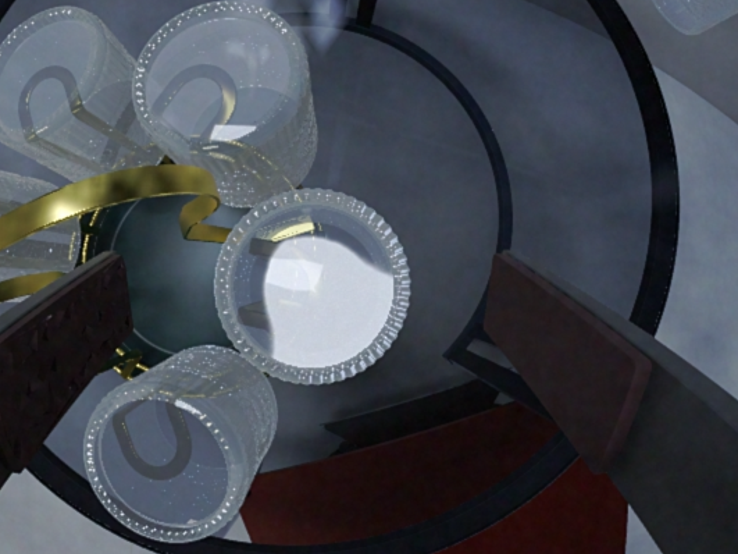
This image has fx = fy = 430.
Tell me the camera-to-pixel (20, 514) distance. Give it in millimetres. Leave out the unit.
660
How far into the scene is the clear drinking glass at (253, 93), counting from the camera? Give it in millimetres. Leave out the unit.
148
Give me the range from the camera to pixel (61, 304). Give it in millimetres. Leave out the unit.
62
